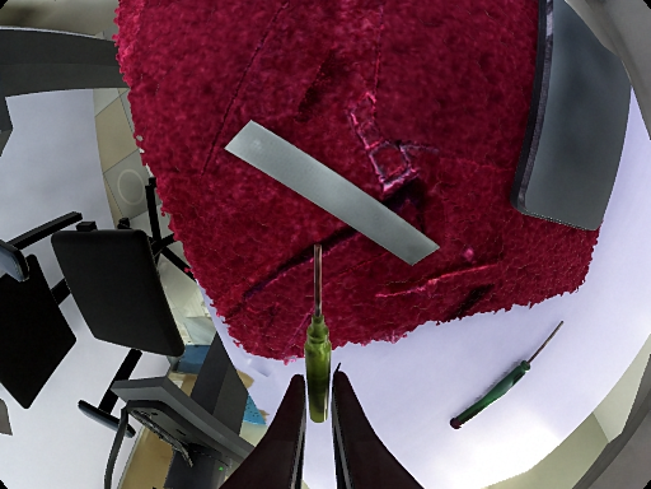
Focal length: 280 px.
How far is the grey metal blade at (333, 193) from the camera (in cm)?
11.5
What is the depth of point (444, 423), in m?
0.219
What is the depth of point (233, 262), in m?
0.131
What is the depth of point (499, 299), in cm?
14.1
